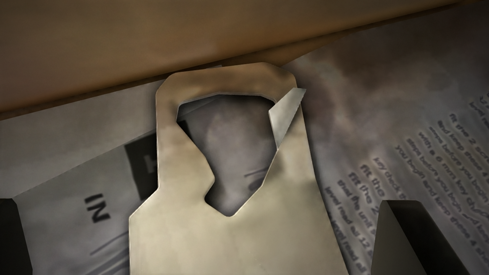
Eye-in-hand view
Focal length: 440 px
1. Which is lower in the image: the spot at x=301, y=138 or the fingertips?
the fingertips
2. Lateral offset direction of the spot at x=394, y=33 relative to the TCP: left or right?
right
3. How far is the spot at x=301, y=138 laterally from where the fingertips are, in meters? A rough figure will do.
right 0.03 m
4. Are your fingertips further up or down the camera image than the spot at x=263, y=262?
up
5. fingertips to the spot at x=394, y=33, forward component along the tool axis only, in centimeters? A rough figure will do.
approx. 8 cm
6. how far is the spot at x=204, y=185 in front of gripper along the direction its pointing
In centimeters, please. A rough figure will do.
approx. 3 cm
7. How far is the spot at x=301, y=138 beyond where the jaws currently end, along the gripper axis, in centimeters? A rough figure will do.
approx. 4 cm
